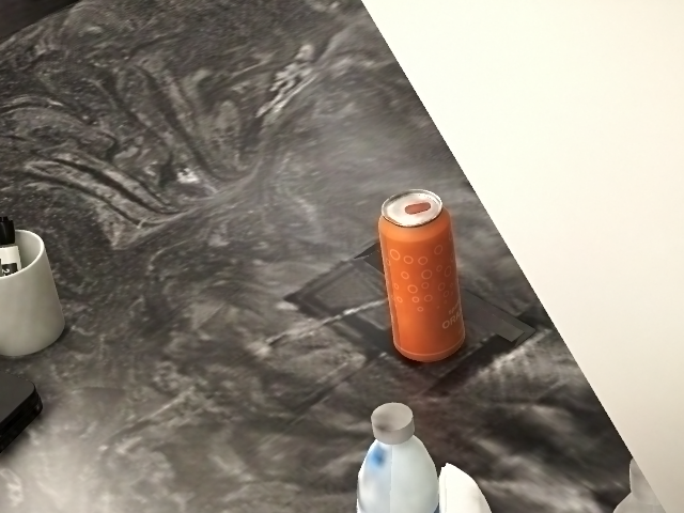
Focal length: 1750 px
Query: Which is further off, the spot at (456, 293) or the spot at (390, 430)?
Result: the spot at (456, 293)
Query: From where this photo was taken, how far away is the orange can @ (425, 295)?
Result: 1.56 meters
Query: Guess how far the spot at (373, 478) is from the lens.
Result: 1.26 meters
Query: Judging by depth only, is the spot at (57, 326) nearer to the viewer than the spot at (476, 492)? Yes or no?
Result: no
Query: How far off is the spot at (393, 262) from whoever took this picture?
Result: 1.55 meters
